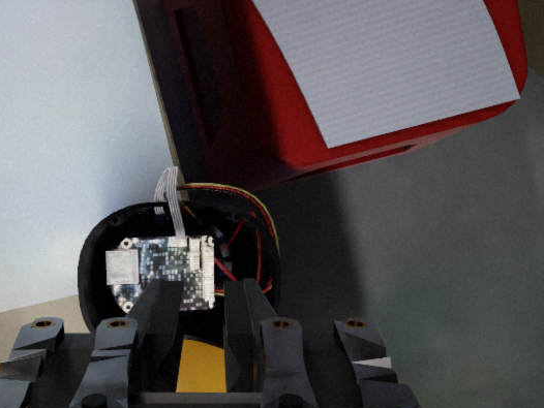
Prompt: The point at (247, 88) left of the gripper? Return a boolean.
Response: False

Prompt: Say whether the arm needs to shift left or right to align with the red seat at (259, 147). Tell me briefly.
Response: Confirmed: right.

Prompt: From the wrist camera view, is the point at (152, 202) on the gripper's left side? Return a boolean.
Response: True

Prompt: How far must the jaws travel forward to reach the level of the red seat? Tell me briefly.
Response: 36.7 cm ahead.

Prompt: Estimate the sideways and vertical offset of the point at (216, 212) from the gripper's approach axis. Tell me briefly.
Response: You'd move 0.5 cm right and 2.7 cm up.

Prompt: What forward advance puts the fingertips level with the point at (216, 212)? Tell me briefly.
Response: Estimated 6.7 cm.

